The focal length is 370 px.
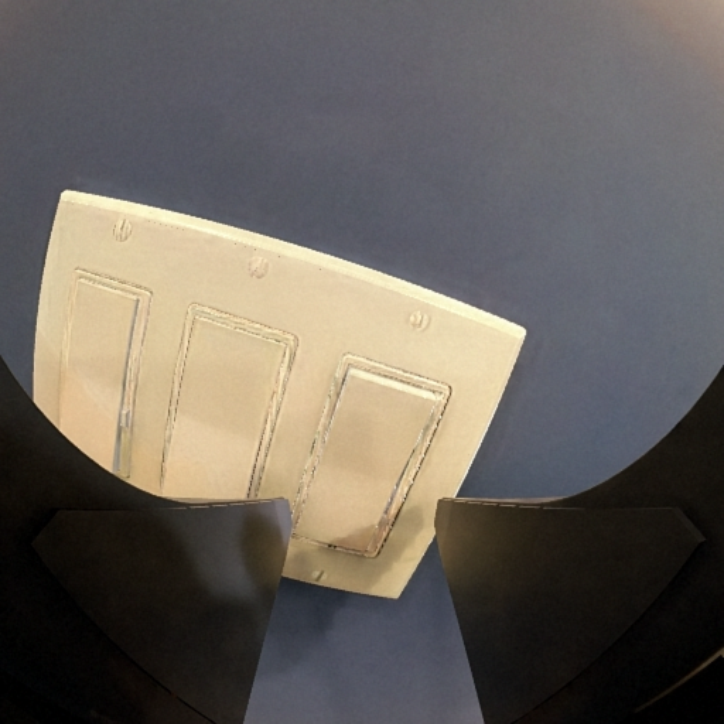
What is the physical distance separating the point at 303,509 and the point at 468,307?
80 millimetres

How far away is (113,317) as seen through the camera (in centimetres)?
9.3

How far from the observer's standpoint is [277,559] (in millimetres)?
87

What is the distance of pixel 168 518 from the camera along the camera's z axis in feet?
0.129

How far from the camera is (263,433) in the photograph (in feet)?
0.343

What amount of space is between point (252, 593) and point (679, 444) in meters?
0.079

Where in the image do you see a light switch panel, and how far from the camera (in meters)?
[341, 318], 0.098 meters

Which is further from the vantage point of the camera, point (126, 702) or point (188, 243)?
point (188, 243)

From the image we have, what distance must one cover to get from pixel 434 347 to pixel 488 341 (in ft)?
0.054

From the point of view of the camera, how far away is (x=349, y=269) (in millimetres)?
97

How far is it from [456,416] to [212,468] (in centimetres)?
7.6

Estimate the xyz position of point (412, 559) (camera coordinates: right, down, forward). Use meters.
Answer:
(0.018, 0.071, 0.119)

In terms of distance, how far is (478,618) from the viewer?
0.204 feet

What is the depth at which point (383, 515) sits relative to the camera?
0.113 meters

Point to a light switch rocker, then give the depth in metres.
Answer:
[335,499], 0.109 metres

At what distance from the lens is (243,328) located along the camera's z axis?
9.7cm

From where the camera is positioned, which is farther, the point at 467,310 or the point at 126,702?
the point at 467,310

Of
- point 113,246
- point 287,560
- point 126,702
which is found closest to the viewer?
point 126,702

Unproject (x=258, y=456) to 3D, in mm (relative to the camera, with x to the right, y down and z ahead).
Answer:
(-32, 29, 106)
